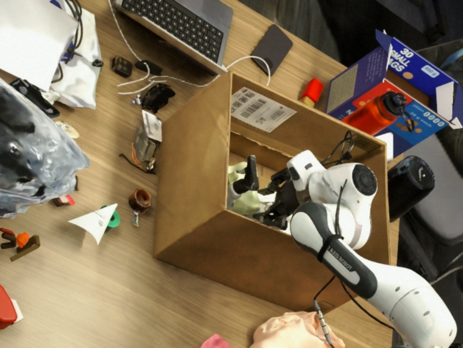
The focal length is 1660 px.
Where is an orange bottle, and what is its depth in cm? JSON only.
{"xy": [370, 112], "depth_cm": 395.7}
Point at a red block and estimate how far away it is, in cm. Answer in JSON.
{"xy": [313, 87], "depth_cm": 412.4}
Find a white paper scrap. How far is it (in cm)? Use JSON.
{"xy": [100, 219], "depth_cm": 347.0}
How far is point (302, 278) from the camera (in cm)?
367.5
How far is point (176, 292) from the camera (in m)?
3.599
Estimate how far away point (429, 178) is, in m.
4.045
